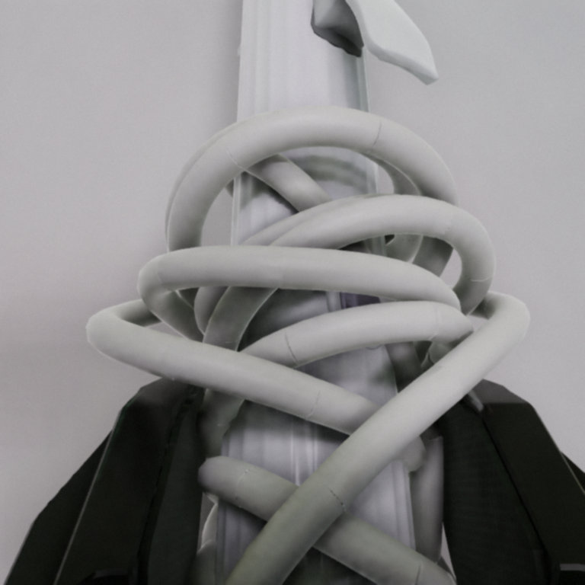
Input: Is point x=351, y=184 located more distant from the camera compared to point x=170, y=478? Write 1 for yes and 0 for no.
Output: 1
Input: If you measured straight from point x=351, y=184 to point x=204, y=323 with a ruler, what would you get? In centimeters, please. Tell me briefly.
Output: Close to 3.4 centimetres.
Input: Would you say point x=500, y=294 is behind point x=211, y=180, depth-wise, from the camera's view? Write 1 for yes and 0 for no.
Output: 1
Input: depth from camera for point x=314, y=311
In centimeters, please. Tell me briefly.
Output: Roughly 8.7 centimetres.
Input: Estimate how far from the lens point x=470, y=305 is. In centimeters, please. Tell me briefly.
Output: That's 10.3 centimetres.
Input: From the camera, how far is point x=204, y=323? In centimeters, please. Tell me briefly.
Output: 9.9 centimetres from the camera.
